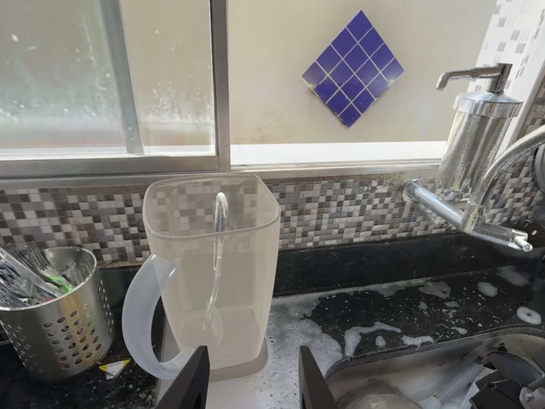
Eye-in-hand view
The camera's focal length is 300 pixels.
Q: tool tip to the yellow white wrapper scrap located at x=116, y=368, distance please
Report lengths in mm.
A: approximately 385 mm
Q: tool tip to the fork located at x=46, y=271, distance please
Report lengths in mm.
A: approximately 402 mm
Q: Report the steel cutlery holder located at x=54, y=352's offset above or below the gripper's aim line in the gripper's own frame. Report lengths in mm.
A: down: 219 mm
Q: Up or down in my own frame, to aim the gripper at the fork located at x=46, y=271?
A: down
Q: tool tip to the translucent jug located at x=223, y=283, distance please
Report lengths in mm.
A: approximately 208 mm
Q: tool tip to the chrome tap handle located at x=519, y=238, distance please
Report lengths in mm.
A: approximately 409 mm
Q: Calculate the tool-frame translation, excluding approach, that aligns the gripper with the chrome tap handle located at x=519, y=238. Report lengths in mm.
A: right: 318 mm; down: 104 mm
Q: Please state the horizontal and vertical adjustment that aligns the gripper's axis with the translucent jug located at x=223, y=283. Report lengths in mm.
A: left: 45 mm; down: 115 mm
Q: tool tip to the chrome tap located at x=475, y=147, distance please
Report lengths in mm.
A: approximately 414 mm
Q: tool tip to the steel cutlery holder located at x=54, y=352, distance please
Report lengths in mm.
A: approximately 373 mm
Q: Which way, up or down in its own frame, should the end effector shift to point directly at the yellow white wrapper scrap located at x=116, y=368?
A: down
